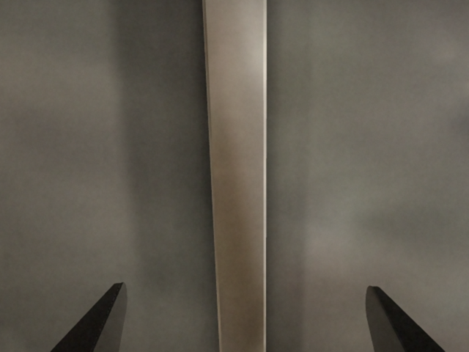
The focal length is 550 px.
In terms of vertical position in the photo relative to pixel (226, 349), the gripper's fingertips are further up.
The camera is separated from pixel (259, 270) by 14 cm.
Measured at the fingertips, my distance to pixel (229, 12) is 6 cm.
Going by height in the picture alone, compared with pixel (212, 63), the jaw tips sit lower.
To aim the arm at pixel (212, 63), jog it 1 cm to the left and 4 cm up.
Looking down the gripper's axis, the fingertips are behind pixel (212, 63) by 3 cm.
